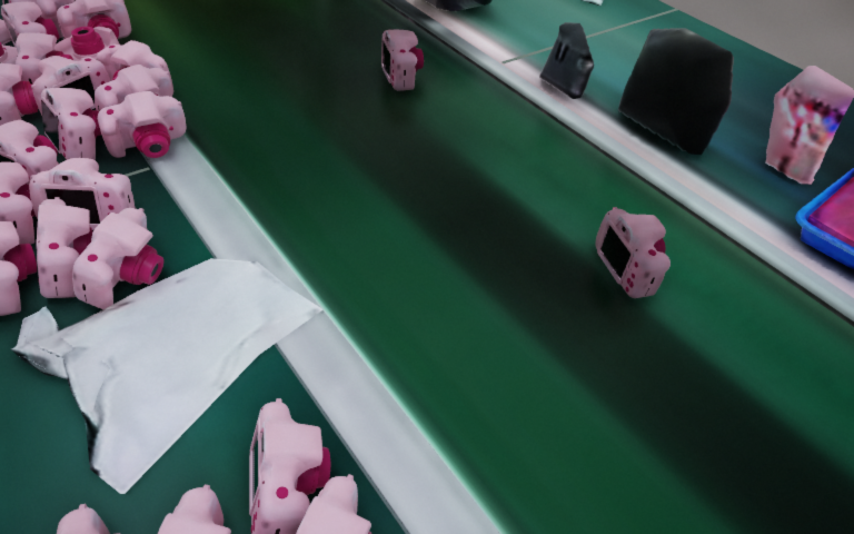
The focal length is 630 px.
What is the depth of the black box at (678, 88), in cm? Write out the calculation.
True size: about 12.1 cm
Endpoints: (655, 133), (705, 39)
Size in the image = sqrt((705 - 655)^2 + (133 - 39)^2) = 106 px
Distance from the camera = focal length * true size / size in the image = 630 * 12.1 / 106 = 71.9 cm
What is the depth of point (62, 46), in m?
0.788
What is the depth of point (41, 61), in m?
0.694
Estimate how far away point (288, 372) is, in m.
0.506
